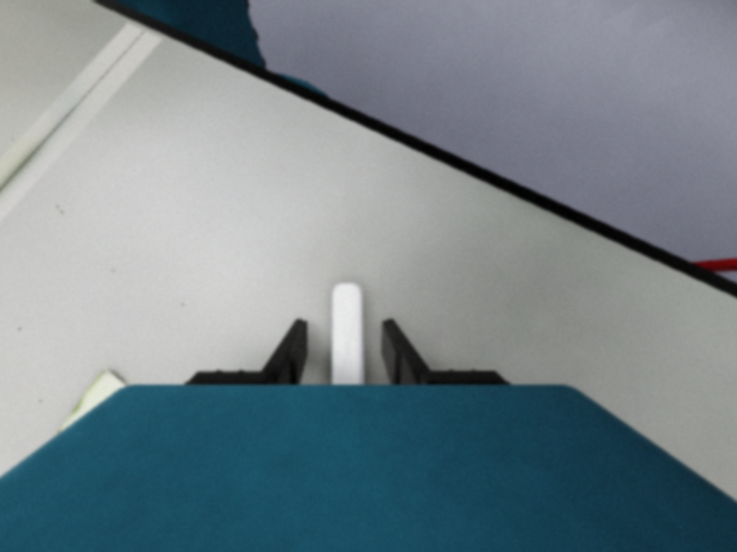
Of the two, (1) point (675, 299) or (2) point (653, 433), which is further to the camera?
(1) point (675, 299)

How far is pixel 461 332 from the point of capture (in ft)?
0.610

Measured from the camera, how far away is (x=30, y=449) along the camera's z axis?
139mm

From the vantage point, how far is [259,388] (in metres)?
0.071

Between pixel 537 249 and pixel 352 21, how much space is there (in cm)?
152.9

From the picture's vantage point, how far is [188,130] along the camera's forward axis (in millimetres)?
196

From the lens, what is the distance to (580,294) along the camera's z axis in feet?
0.660

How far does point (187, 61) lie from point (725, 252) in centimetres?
170.9

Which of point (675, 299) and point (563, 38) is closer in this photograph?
point (675, 299)

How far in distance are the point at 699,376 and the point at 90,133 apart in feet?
1.569

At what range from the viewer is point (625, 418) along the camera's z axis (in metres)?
0.186

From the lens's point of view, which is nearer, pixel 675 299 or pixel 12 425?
pixel 12 425

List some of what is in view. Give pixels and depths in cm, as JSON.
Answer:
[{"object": "white stick", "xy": [349, 328], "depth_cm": 17.0}]

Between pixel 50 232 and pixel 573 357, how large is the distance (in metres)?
0.383

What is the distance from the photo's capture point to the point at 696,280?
0.698 feet

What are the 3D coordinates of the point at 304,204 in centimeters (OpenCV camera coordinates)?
(-5.2, -5.4, 19.3)

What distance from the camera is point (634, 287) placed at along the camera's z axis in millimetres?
207

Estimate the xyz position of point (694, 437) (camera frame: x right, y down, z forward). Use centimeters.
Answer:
(20.0, 10.1, 18.8)
